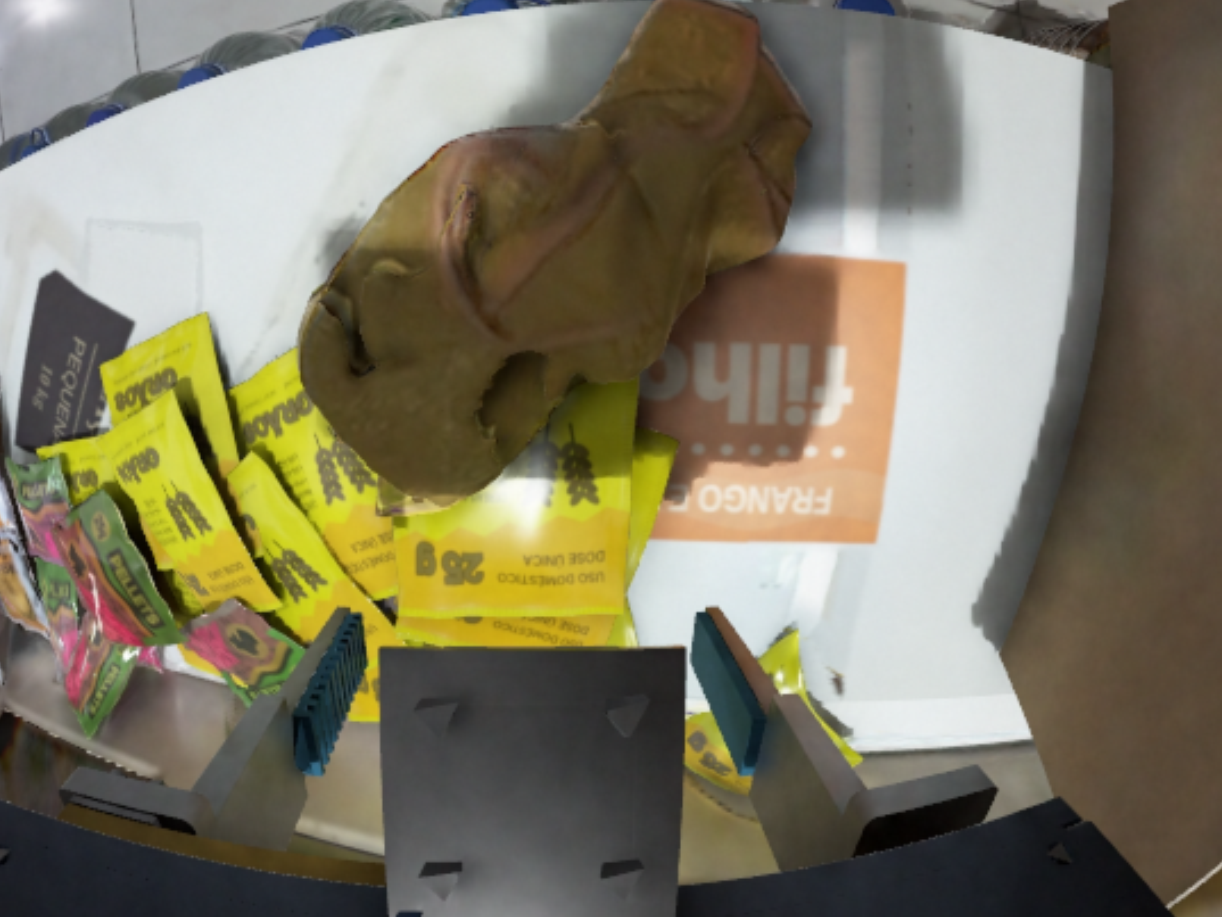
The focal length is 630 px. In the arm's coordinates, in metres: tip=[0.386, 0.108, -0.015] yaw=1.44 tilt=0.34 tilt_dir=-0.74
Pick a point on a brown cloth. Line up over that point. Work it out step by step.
Brown cloth: pixel (517, 221)
Spot straight below the gripper: (560, 522)
Offset right in the picture ≈ -0.015 m
Offset up in the picture ≈ 0.095 m
Picture right, in the arm's axes = (cos(yaw), sin(yaw)) = (cos(1.44), sin(1.44)) = (0.130, 0.991)
Picture up, in the arm's axes = (-sin(yaw), cos(yaw)) = (-0.991, 0.130)
Move = offset right × picture right + offset up × picture up = -0.015 × (0.130, 0.991) + 0.095 × (-0.991, 0.130) = (-0.096, -0.003) m
New position = tip + move = (0.386, 0.108) + (-0.096, -0.003) = (0.290, 0.105) m
Length of the move = √((-0.096)² + (-0.003)²) = 0.096 m
Lined up to begin with (within 0.02 m)? 0.096 ≥ 0.02, so no
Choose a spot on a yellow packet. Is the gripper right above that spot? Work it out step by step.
Yellow packet: pixel (185, 529)
Spot straight below the gripper: (560, 522)
Offset right in the picture ≈ -0.164 m
Offset up in the picture ≈ -0.028 m
Picture right, in the arm's axes = (cos(yaw), sin(yaw)) = (cos(1.44), sin(1.44)) = (0.130, 0.991)
Picture up, in the arm's axes = (-sin(yaw), cos(yaw)) = (-0.991, 0.130)
Move = offset right × picture right + offset up × picture up = -0.164 × (0.130, 0.991) + (-0.028) × (-0.991, 0.130) = (0.006, -0.166) m
New position = tip + move = (0.386, 0.108) + (0.006, -0.166) = (0.392, -0.058) m
Length of the move = √(0.006² + (-0.166)²) = 0.166 m
Lined up (within 0.02 m)? 0.166 ≥ 0.02, so no
